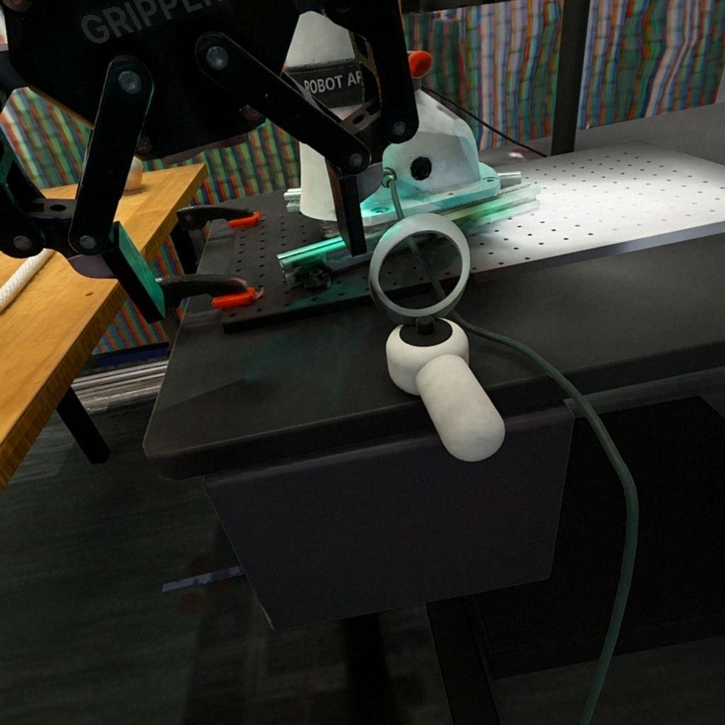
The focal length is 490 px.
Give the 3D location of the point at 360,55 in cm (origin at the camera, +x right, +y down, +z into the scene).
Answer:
(-0.1, -10.9, 17.3)

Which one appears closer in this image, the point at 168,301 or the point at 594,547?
the point at 168,301

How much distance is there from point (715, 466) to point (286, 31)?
3.553 ft

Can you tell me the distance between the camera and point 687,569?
778 mm

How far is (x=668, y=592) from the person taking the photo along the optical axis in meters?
0.753

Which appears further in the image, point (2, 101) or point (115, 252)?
point (115, 252)

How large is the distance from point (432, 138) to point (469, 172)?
0.182ft

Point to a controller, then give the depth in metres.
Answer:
(440, 350), 0.312 metres

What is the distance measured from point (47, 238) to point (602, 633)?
844mm

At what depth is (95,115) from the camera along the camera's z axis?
0.488 ft

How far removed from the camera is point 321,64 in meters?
0.440

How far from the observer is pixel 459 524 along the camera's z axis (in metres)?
0.392

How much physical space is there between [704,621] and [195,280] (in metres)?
0.861

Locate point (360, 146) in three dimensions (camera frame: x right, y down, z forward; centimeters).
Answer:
(-0.1, -7.9, 17.8)

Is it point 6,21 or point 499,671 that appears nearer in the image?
point 6,21

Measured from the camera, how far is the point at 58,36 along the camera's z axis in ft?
0.436

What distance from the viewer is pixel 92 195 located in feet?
0.526

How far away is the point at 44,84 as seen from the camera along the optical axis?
139 mm
